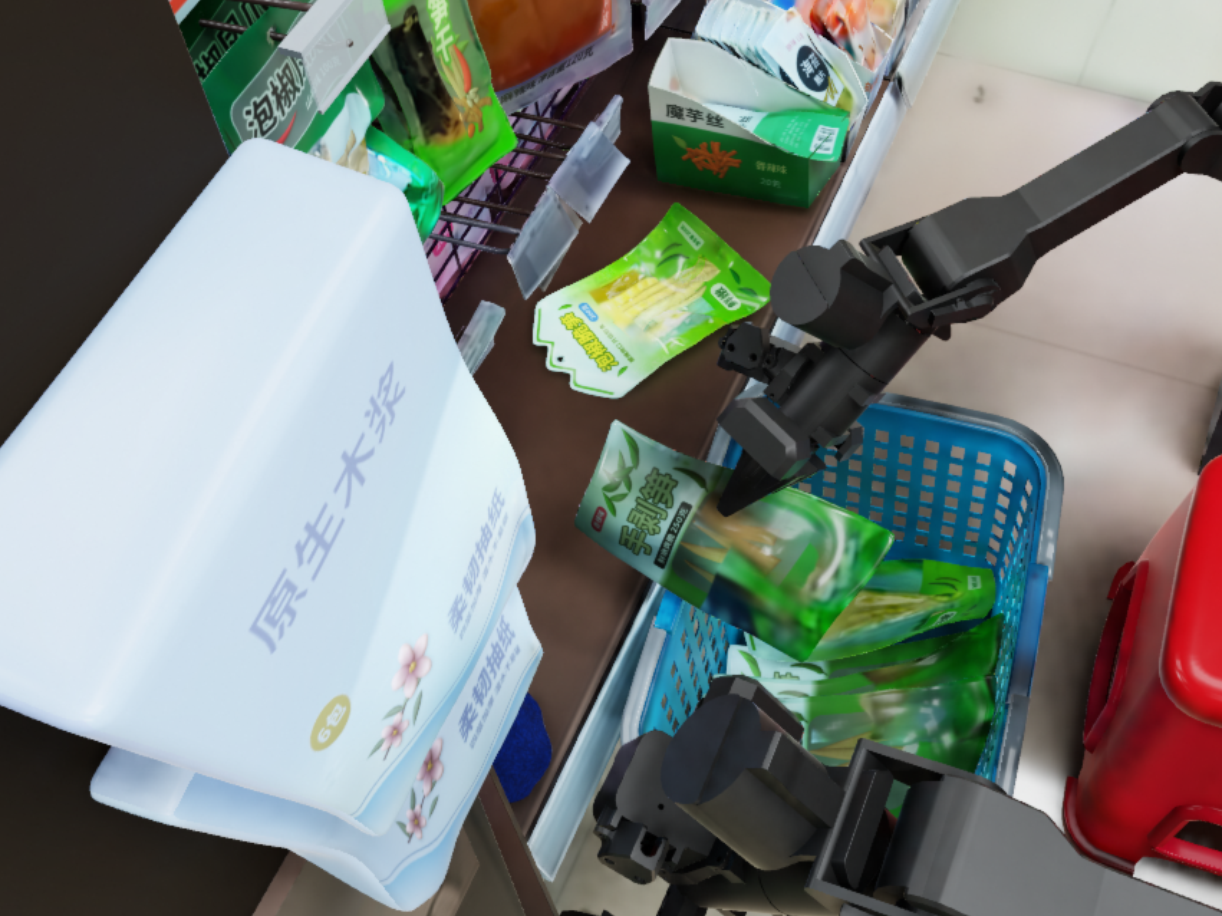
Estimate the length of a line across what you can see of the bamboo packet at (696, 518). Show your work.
Real size: about 22.7 cm
Edges: (596, 466), (851, 600)
Size in pixels = sqrt((851 - 596)^2 + (600 - 466)^2) = 288 px
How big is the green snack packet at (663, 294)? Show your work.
Real size: about 20.1 cm
Edges: (558, 371), (729, 246)
Size in pixels = sqrt((729 - 558)^2 + (371 - 246)^2) = 212 px
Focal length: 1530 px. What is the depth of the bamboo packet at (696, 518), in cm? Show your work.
Distance from the camera = focal length * real size / size in pixels = 1530 * 22.7 / 288 = 120.6 cm
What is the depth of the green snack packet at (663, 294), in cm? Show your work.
Distance from the camera = focal length * real size / size in pixels = 1530 * 20.1 / 212 = 145.1 cm
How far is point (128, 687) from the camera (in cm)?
40.4
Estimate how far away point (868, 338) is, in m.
1.052
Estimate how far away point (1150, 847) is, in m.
1.243
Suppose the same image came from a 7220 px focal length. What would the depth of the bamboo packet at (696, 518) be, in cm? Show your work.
Distance from the camera = focal length * real size / size in pixels = 7220 * 22.7 / 288 = 569.1 cm
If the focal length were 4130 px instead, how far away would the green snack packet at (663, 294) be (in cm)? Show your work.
Distance from the camera = focal length * real size / size in pixels = 4130 * 20.1 / 212 = 391.6 cm
